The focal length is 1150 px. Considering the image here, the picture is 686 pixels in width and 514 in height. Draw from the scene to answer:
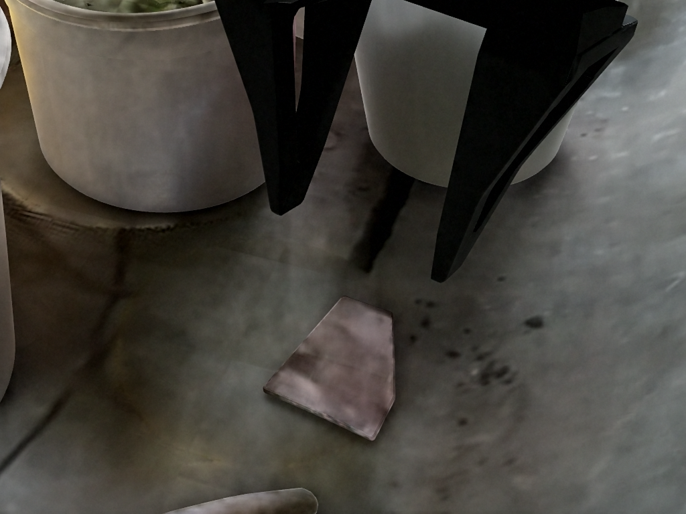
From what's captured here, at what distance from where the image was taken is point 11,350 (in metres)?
0.33

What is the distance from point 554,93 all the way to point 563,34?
0.042ft

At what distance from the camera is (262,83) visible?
28.5cm

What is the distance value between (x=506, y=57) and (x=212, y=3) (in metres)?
0.12

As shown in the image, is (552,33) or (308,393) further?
(308,393)

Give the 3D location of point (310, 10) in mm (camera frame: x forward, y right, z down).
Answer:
(316, -9, -68)

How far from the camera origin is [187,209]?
391mm

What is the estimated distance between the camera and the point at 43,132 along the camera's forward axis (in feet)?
1.28

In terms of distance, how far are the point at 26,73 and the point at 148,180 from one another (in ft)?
0.17

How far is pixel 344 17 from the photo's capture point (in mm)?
313

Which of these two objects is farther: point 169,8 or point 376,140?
point 376,140

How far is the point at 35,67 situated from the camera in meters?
0.37

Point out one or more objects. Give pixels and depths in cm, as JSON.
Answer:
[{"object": "pink shard", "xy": [309, 380], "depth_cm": 34.1}]

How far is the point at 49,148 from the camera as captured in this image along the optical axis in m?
0.39

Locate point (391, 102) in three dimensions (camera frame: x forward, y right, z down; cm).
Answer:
(38.7, 1.6, -5.2)

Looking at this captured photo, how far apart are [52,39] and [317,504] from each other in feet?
0.52

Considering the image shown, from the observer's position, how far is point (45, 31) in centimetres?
34.7

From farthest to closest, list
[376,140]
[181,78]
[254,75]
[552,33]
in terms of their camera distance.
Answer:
[376,140] > [181,78] > [254,75] > [552,33]
